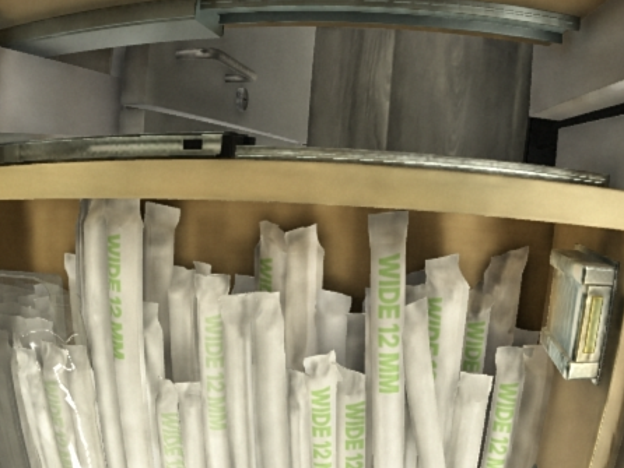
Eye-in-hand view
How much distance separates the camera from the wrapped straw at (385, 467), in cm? 19.5 cm
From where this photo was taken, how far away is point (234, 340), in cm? 21.0 cm
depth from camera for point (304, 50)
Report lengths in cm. 73.8 cm
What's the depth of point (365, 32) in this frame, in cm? 89.4 cm
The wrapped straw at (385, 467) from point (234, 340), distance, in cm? 8.4 cm
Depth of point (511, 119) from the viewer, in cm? 86.7 cm
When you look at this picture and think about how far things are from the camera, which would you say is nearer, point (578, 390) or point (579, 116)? point (578, 390)
